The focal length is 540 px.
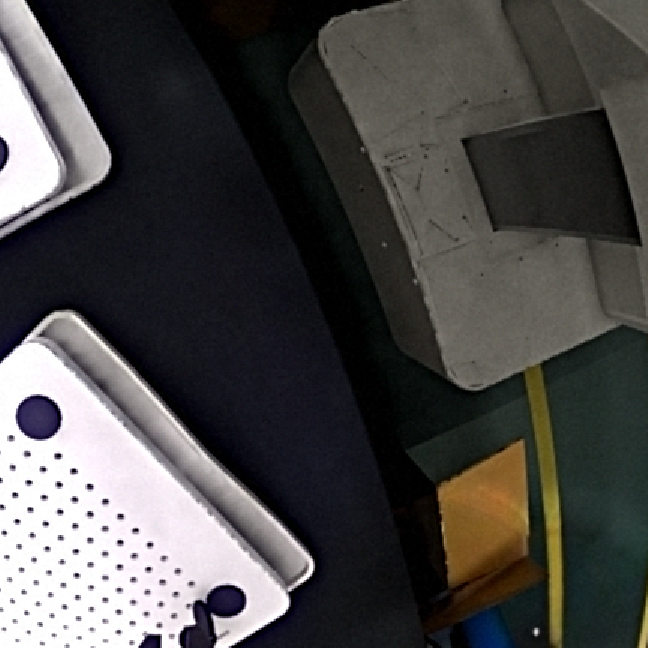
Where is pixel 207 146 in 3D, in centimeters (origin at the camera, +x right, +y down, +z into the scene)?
(-2.5, -4.4, 12.7)

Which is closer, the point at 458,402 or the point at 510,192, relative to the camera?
the point at 510,192

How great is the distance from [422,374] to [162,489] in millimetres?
874

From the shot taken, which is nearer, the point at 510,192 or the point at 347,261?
the point at 510,192

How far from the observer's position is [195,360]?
13.4 cm

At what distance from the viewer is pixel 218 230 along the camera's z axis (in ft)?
0.430

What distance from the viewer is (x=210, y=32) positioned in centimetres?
70.5

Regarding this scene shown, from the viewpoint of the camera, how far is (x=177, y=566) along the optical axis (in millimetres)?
129

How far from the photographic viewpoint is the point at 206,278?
132mm

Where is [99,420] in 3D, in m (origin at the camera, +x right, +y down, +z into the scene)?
(-0.053, 0.022, 0.118)

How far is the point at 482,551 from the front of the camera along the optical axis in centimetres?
66.6

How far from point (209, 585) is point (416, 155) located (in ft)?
1.973

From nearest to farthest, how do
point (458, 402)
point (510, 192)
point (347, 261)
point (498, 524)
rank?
point (510, 192) < point (498, 524) < point (347, 261) < point (458, 402)

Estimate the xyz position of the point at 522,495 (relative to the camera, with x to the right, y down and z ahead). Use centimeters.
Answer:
(27.5, 20.6, 67.4)

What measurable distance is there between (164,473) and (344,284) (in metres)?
0.794

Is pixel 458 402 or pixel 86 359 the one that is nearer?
pixel 86 359

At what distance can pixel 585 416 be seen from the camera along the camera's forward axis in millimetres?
1087

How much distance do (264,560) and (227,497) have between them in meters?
0.026

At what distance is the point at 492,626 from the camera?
71.4 centimetres

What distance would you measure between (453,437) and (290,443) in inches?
36.20

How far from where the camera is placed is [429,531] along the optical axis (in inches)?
26.82

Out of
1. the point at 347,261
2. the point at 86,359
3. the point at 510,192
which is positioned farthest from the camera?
the point at 347,261
